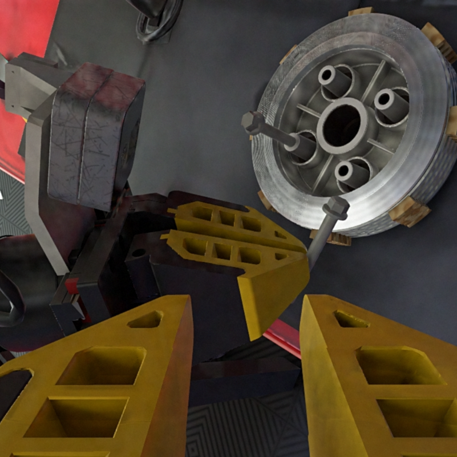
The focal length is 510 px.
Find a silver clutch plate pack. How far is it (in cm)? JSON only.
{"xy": [307, 86], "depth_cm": 28.2}
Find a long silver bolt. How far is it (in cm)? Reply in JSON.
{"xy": [335, 206], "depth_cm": 21.4}
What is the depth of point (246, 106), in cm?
33.9
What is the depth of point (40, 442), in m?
0.062
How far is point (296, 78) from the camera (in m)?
0.275
